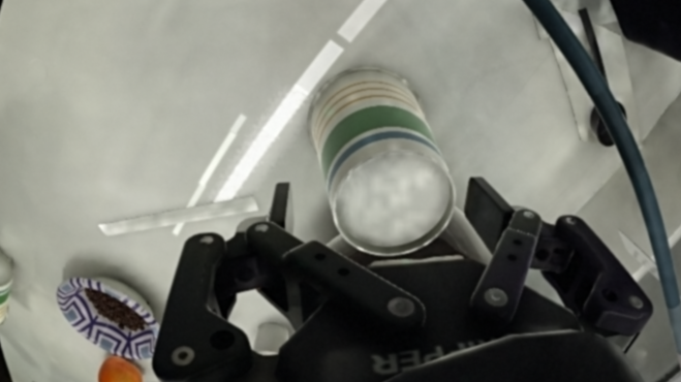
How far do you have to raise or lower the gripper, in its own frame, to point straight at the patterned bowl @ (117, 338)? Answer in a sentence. The up/down move of the end effector in its own frame that lines it up with the patterned bowl @ (117, 338) is 26.4 cm down.
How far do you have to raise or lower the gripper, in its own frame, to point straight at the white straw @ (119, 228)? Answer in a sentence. The up/down move of the end effector in its own frame that lines it up with the white straw @ (119, 228) is 8.9 cm down.
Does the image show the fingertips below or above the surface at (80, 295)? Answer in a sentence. In the image, the fingertips are above the surface at (80, 295).
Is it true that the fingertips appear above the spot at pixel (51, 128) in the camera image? No.
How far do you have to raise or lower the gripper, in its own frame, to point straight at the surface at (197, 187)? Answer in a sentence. The up/down move of the end effector in its own frame that lines it up with the surface at (197, 187) is 4.7 cm down.
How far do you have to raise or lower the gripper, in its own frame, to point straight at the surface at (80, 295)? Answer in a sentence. The up/down move of the end effector in its own frame that lines it up with the surface at (80, 295) is 19.2 cm down.
